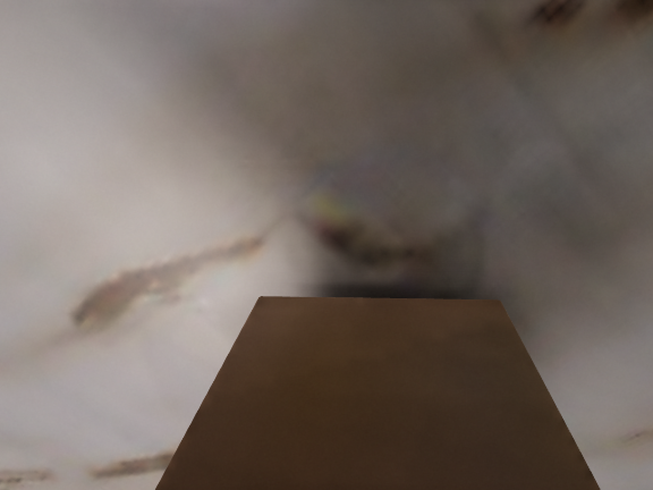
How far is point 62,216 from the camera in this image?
11.4 centimetres

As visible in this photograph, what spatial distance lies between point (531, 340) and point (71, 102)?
5.57 inches

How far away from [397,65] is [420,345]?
6.3 centimetres

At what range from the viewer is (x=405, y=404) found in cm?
6.2

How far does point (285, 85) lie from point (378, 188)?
0.034m

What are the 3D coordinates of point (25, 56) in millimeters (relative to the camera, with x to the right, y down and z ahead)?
(-70, -44, 97)

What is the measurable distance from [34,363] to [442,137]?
149mm

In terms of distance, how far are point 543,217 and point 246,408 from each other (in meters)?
0.085

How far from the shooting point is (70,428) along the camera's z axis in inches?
5.90

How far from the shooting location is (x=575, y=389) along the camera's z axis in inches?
4.60

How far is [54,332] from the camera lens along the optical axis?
0.432 ft

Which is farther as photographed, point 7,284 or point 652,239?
point 7,284

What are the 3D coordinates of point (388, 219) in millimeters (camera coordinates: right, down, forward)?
(17, -7, 102)

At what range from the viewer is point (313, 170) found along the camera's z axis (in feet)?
0.325

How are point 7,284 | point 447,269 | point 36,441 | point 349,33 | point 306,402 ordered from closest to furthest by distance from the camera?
point 306,402 < point 349,33 < point 447,269 < point 7,284 < point 36,441

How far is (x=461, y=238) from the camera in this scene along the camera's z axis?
10.1cm

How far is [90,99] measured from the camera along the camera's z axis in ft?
0.326

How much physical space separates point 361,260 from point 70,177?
3.17 inches

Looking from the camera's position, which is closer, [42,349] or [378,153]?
[378,153]

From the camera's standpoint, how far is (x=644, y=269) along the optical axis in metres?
0.098

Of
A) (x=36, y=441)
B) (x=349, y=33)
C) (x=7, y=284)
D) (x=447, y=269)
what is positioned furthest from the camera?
(x=36, y=441)

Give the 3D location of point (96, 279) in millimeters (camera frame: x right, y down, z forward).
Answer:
(-67, 10, 121)
